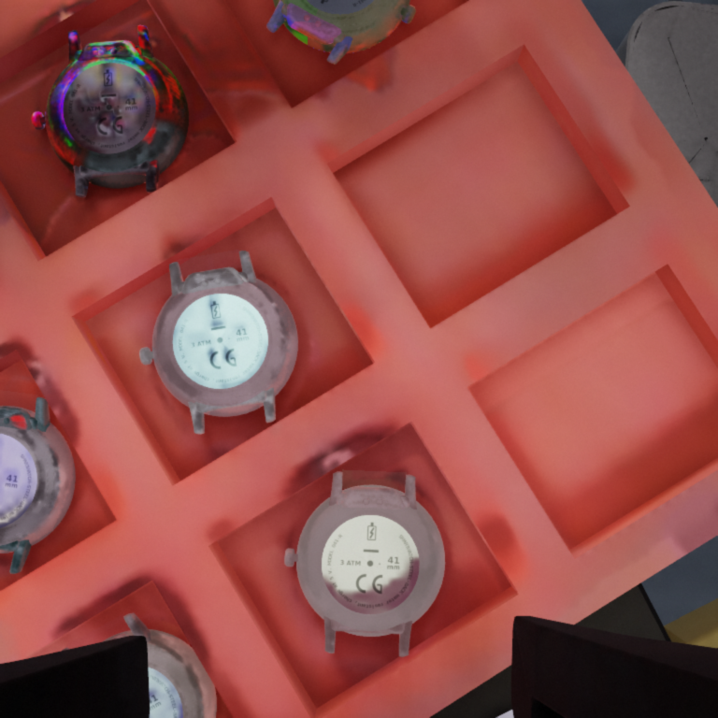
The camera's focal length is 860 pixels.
**Please give the horizontal and the vertical move that line up the jaws with the watch at (114, 132). Round it.**
Left: 7 cm, then up: 9 cm

**To center the gripper on the point at (546, 177), go left or right?**
Right

**How far off is the point at (14, 461) from the fingertips in each gripper direction? Round it.**
Left: 9 cm, then up: 0 cm, then forward: 11 cm

